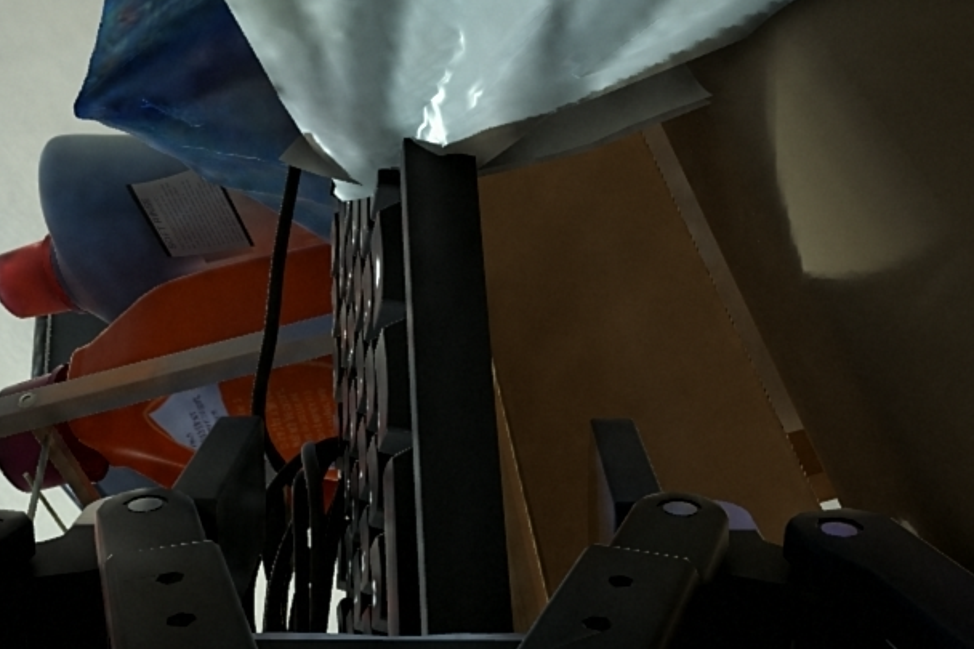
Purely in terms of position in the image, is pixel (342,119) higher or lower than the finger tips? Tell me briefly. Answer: In the image, pixel (342,119) appears higher than the finger tips.
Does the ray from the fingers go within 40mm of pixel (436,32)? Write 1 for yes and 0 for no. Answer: 0
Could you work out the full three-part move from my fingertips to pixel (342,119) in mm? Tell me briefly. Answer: About 16mm to the left, 57mm up and 26mm forward.
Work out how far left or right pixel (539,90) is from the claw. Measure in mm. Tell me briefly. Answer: Probably 19mm to the right.
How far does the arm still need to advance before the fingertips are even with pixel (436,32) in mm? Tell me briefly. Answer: Pixel (436,32): 13mm.
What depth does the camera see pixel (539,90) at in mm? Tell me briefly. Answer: About 197mm.
